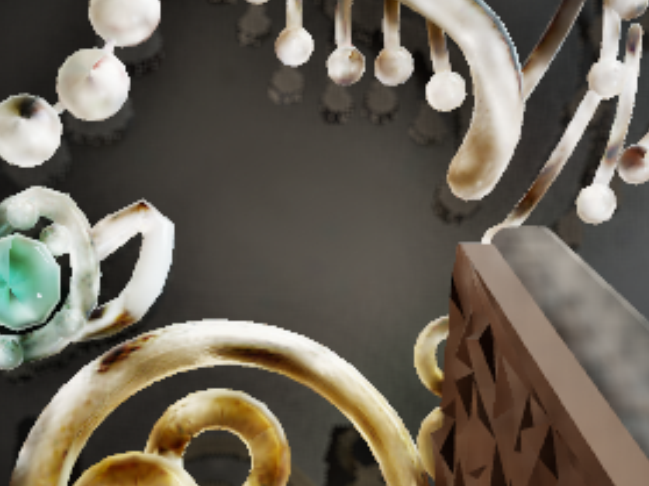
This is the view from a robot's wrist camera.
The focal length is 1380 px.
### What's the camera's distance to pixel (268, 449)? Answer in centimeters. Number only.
8.6

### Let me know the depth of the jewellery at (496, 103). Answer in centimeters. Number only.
12.0

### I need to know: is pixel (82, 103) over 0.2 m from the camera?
no

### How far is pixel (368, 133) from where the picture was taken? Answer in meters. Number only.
0.126

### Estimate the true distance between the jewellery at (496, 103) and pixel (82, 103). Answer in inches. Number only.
1.4

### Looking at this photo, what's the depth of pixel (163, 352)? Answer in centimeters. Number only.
8.7

